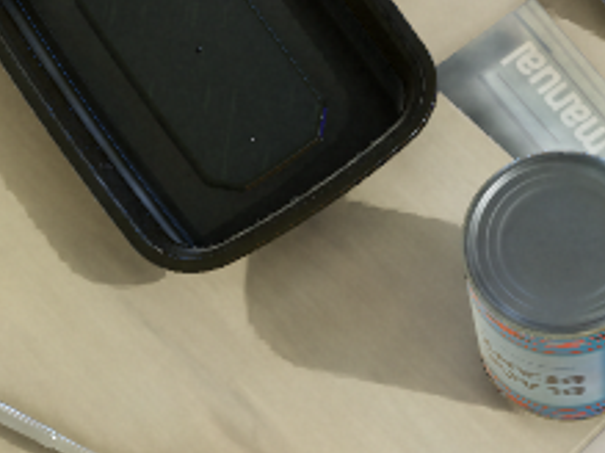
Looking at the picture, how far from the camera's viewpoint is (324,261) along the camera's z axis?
90.5cm

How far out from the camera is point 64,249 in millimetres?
924

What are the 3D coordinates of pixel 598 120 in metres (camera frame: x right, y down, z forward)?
(0.134, -0.048, 0.944)

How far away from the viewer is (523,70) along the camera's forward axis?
0.96 meters

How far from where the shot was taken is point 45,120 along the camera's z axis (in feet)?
2.94

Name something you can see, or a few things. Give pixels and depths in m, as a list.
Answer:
- blue can (534, 285): 0.770 m

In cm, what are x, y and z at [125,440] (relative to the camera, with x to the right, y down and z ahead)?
(-7.4, 9.0, 88.9)

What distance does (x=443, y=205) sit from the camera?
906 millimetres

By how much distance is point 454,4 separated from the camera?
38.57 inches

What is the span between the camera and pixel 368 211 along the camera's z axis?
0.91m

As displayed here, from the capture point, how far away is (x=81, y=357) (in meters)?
0.91
